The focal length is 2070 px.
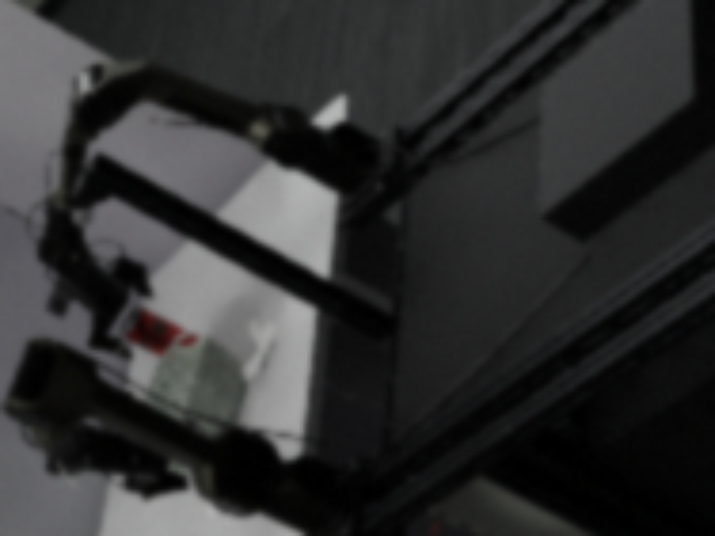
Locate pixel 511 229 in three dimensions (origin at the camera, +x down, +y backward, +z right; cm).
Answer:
(-4.8, -266.3, 19.6)

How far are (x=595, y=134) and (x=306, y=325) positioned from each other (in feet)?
2.358

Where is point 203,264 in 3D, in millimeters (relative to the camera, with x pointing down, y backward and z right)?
(-6, -3486, -260)

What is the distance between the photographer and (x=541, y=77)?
109.94 inches

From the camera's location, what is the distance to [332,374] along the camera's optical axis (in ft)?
12.535

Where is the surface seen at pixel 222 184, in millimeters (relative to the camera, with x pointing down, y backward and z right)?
(-141, -3495, -228)

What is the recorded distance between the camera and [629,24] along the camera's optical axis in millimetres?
2511

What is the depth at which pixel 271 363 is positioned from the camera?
3.069 meters

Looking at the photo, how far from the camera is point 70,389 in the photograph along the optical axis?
96.38 inches

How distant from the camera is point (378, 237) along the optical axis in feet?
11.722

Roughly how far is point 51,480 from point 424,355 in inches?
34.25

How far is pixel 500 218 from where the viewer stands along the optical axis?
8.868 ft

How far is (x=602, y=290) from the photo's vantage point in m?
2.413

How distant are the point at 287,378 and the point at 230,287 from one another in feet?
1.246

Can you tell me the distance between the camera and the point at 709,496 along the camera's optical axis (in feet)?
8.896
